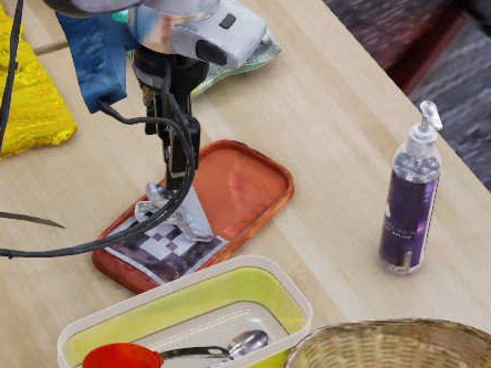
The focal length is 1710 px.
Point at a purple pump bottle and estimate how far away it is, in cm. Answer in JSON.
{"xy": [424, 179], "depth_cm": 165.3}
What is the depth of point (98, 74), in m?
1.546
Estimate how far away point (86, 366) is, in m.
1.598
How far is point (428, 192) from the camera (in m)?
1.669
